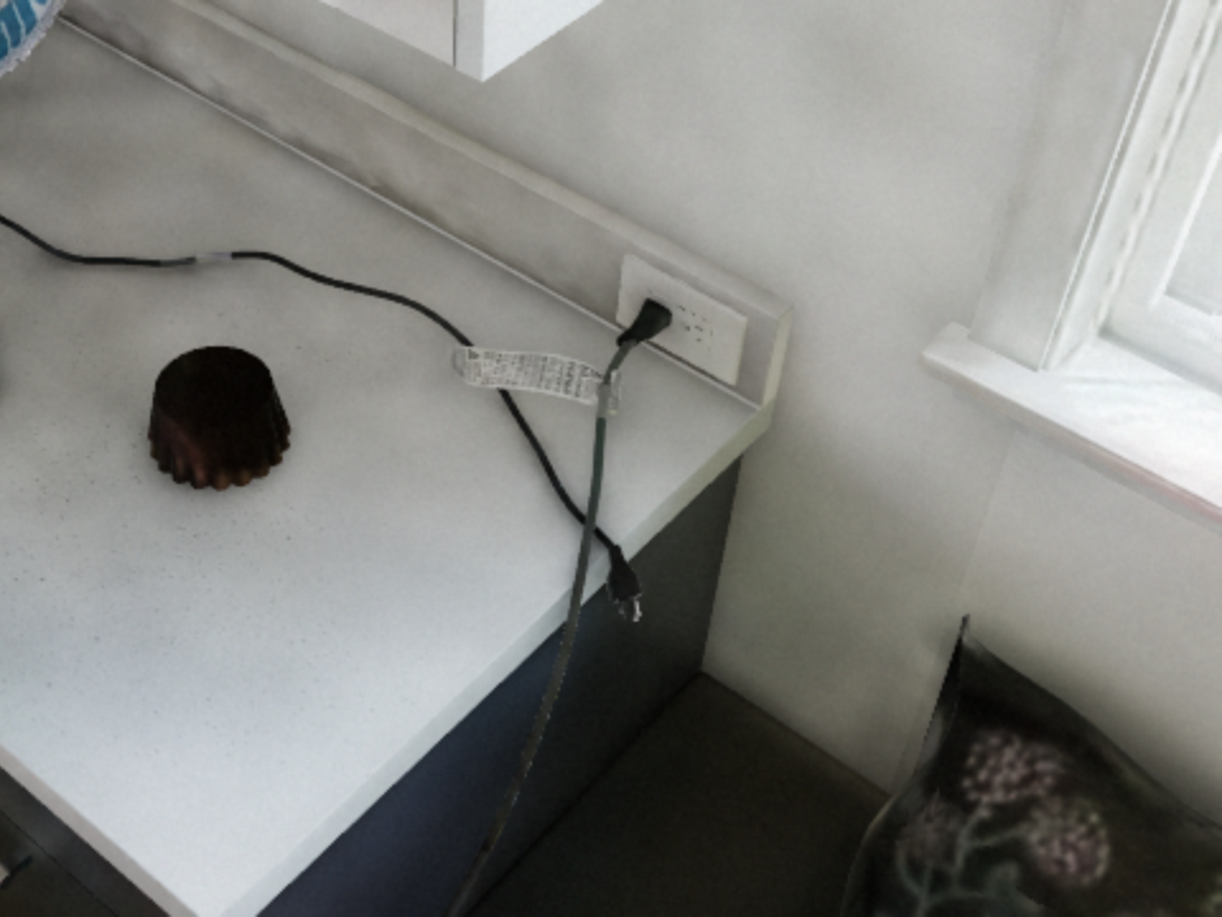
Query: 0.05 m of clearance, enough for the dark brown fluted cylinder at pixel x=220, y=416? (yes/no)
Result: No.
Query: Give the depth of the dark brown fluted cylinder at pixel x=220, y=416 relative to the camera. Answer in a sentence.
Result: The dark brown fluted cylinder at pixel x=220, y=416 has a depth from the camera of 1.37 m.
